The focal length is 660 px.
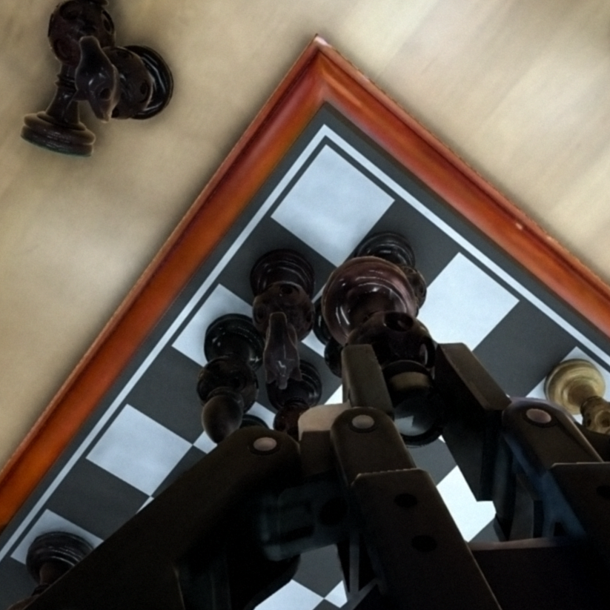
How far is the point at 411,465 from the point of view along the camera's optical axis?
10.7 cm

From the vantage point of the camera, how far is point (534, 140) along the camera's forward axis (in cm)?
31.4

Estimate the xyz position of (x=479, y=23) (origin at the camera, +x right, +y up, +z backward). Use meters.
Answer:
(0.076, 0.122, -0.297)

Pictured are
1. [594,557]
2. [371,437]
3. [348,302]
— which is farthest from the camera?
[348,302]

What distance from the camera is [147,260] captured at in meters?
0.326

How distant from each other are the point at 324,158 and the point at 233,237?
0.053m

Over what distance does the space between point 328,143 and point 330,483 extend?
20.3 cm

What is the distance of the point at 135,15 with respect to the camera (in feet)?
0.951

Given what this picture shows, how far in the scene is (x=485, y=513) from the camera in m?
0.360

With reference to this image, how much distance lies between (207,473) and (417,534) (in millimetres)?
37

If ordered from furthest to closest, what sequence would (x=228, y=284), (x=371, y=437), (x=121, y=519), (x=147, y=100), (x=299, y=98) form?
(x=121, y=519) > (x=228, y=284) > (x=299, y=98) > (x=147, y=100) > (x=371, y=437)

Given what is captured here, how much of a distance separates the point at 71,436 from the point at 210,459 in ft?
0.824

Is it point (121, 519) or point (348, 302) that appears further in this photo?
point (121, 519)

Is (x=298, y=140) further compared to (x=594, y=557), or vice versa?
(x=298, y=140)

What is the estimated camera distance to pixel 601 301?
12.75 inches

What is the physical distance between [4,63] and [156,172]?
0.078 m

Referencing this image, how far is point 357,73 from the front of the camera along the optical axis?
0.947 feet

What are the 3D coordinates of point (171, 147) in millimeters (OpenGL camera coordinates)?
(-61, 72, -308)

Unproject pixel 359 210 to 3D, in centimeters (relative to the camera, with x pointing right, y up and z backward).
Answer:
(2.5, 4.2, -30.2)

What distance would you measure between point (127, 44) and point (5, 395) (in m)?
0.188

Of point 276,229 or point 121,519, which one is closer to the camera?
point 276,229

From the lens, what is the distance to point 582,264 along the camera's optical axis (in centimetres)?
32.2

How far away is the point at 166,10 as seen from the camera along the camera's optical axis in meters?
0.290
